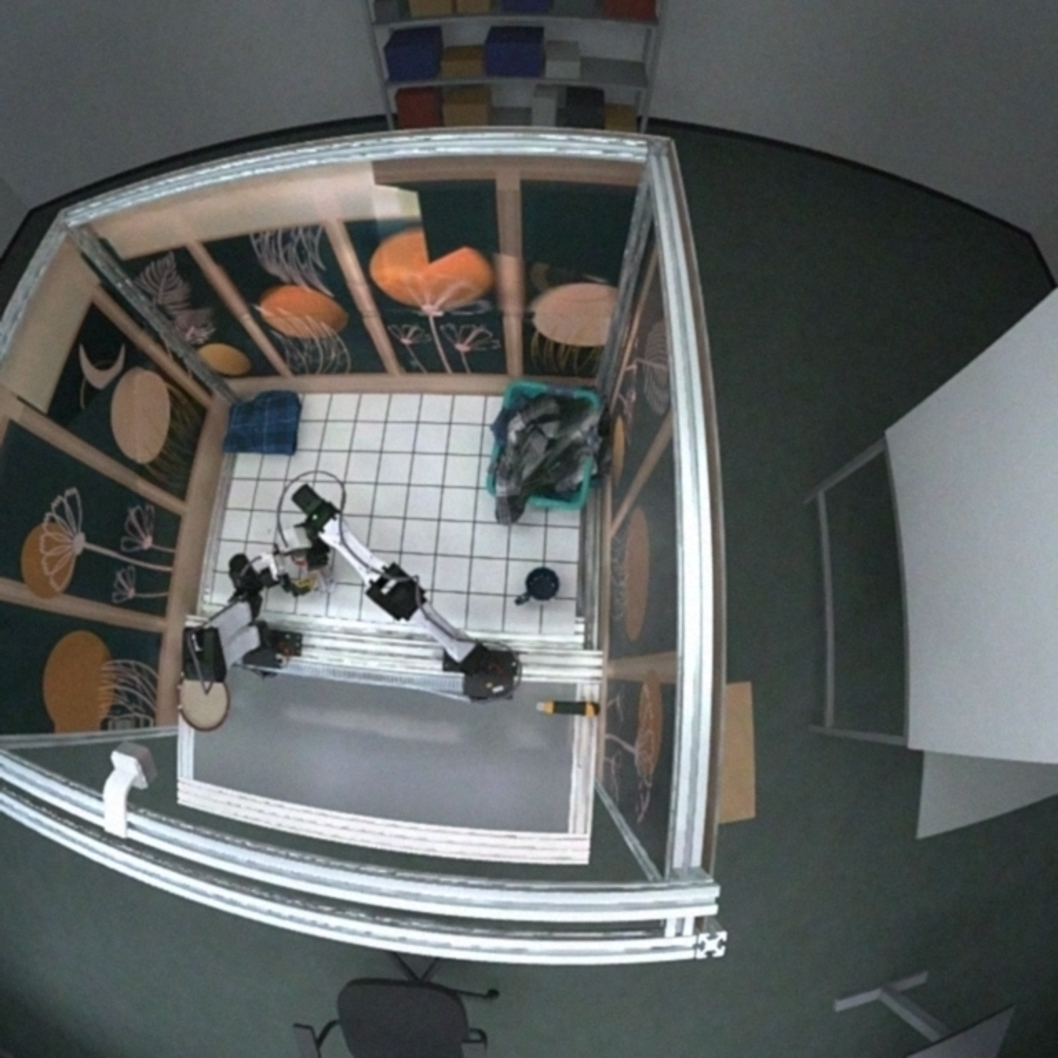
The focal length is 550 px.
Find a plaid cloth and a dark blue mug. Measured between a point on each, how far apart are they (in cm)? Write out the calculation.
Plaid cloth: pixel (539, 464), depth ≈ 141.3 cm
Dark blue mug: pixel (546, 587), depth ≈ 145.8 cm
Offset in the image plane ≈ 32.4 cm
Depth offset = 145.8 − 141.3 = 4.5 cm
Straight-line distance = √(offset in the image plane² + depth offset²) = √(32.4² + 4.5²) = 32.7 cm
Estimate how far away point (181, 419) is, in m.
1.365
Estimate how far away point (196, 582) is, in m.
1.497
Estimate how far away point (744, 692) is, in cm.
139.5
